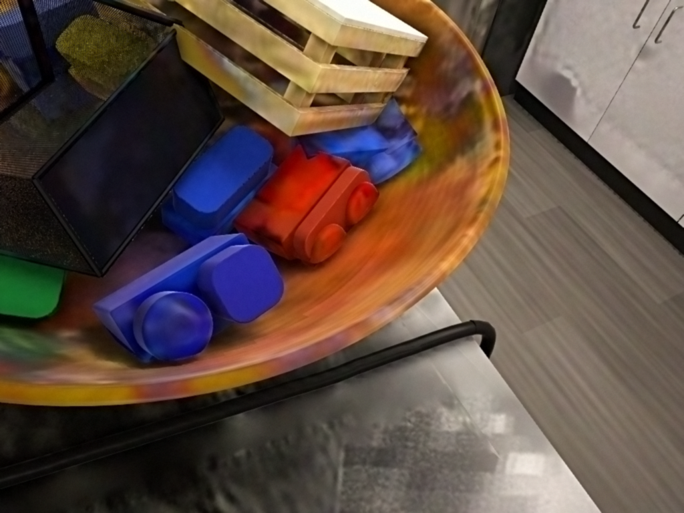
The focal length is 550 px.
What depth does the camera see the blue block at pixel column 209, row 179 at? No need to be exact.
Roughly 28 centimetres.
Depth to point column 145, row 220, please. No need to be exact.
Roughly 25 centimetres.
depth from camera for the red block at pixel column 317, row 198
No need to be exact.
Roughly 29 centimetres.
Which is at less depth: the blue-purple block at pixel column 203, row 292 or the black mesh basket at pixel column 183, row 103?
The blue-purple block.
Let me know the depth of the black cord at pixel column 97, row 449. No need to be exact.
Roughly 23 centimetres.
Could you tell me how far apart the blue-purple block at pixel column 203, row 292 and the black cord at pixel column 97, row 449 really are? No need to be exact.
Roughly 8 centimetres.
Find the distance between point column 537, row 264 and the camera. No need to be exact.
Roughly 166 centimetres.
